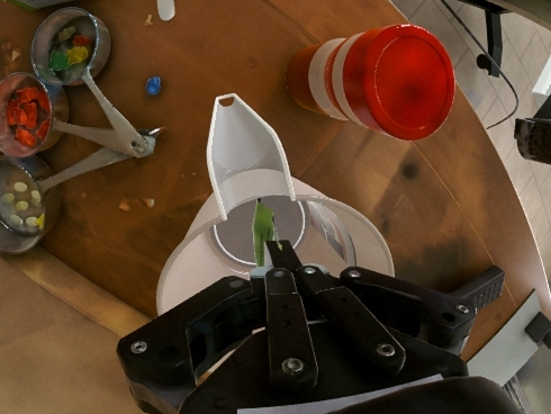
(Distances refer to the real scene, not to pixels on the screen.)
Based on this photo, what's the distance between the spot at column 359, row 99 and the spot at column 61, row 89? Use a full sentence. The real-world distance between the spot at column 359, row 99 and the spot at column 61, row 89 is approximately 22.6 centimetres.
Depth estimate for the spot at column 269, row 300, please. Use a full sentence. The camera sees the spot at column 269, row 300 at a depth of 9.7 centimetres.
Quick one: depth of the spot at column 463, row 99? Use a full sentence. The estimated depth of the spot at column 463, row 99 from the camera is 26.0 centimetres.
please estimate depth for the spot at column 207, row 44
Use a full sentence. Seen from the camera, the spot at column 207, row 44 lies at a depth of 21.1 centimetres.
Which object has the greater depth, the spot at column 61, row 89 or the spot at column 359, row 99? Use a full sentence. In terms of distance to the camera, between the spot at column 61, row 89 and the spot at column 359, row 99 the larger belongs to the spot at column 61, row 89.
